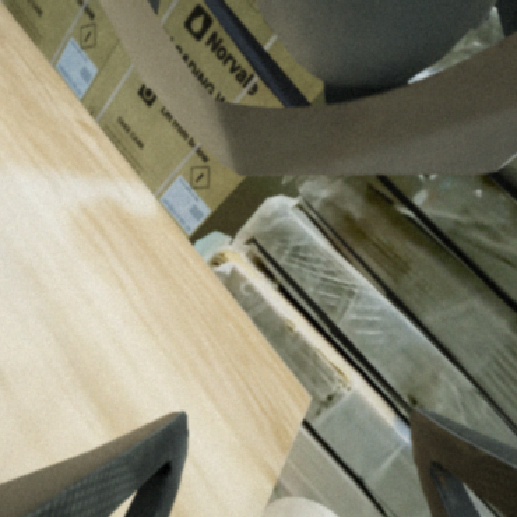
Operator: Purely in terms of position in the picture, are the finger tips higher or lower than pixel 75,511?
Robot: Higher.
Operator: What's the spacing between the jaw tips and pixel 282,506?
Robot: About 0.192m.
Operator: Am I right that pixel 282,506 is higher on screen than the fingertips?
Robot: No.
